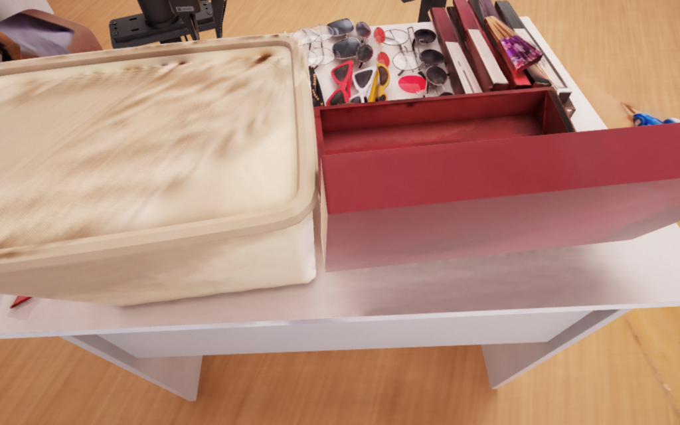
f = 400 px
| nearer of the purple floral fan at pixel (x=518, y=46) and the beige wicker basket at pixel (x=151, y=204) | beige wicker basket |
| farther of the dark red wooden chest at pixel (x=609, y=178) and the folded fan at pixel (x=491, y=67) | folded fan |
| viewer distance to the red cat eye sunglasses at pixel (x=337, y=72) (cm) | 73.3 |
| distance to the dark square sunglasses at pixel (x=349, y=46) minus distance to point (x=184, y=91) (cm) | 40.5 |
| further back: the black round wire sunglasses at pixel (x=425, y=55) or point (x=351, y=204) | black round wire sunglasses at pixel (x=425, y=55) |
